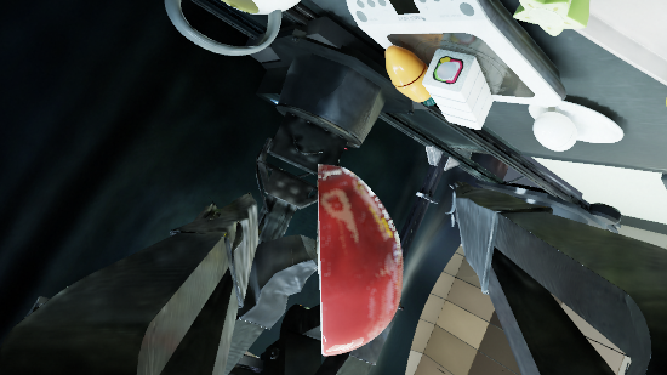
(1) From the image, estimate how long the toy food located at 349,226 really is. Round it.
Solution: 5 cm
